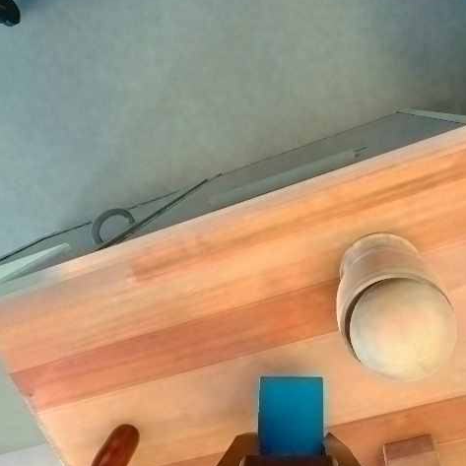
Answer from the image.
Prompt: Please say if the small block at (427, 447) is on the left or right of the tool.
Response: Right, that's it.

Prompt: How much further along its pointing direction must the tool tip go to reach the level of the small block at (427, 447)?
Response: 4.9 centimetres from the fingertips.

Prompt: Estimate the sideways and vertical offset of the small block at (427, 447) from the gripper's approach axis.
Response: Shift 7.6 centimetres to the right and 2.5 centimetres down.

